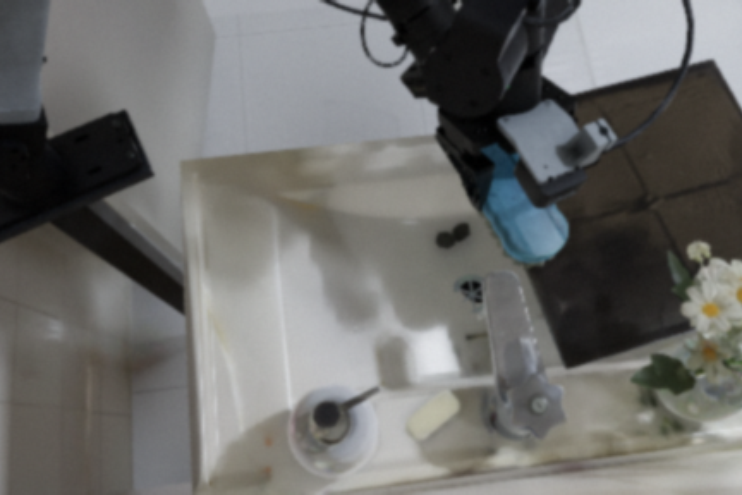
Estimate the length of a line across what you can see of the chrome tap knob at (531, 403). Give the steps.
Actual size ≈ 5.0 cm
Opposite edges: (506, 391), (566, 420)
Size in pixels = √((566 - 506)² + (420 - 391)²) = 67 px
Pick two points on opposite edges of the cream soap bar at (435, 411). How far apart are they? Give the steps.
Actual size ≈ 5.2 cm
Opposite edges: (410, 432), (455, 396)
Size in pixels = √((455 - 410)² + (432 - 396)²) = 58 px
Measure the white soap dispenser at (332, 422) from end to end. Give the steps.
Actual size ≈ 7.2 cm
Opposite edges: (331, 477), (334, 383)
Size in pixels = √((334 - 331)² + (477 - 383)²) = 94 px
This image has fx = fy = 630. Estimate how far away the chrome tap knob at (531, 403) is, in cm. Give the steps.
Distance = focal length × actual size / size in pixels = 630 × 5.0 / 67 = 47.0 cm
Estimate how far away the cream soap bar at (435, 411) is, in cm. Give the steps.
Distance = focal length × actual size / size in pixels = 630 × 5.2 / 58 = 56.5 cm
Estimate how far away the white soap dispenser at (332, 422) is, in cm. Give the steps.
Distance = focal length × actual size / size in pixels = 630 × 7.2 / 94 = 48.3 cm
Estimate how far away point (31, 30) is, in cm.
43.6
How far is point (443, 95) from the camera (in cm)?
43.3
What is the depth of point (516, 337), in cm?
54.1
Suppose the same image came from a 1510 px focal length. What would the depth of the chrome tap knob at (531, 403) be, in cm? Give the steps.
Distance = focal length × actual size / size in pixels = 1510 × 5.0 / 67 = 112.7 cm
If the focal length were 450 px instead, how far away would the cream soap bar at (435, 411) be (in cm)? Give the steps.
Distance = focal length × actual size / size in pixels = 450 × 5.2 / 58 = 40.3 cm
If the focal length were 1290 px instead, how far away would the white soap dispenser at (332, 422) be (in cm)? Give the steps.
Distance = focal length × actual size / size in pixels = 1290 × 7.2 / 94 = 98.8 cm
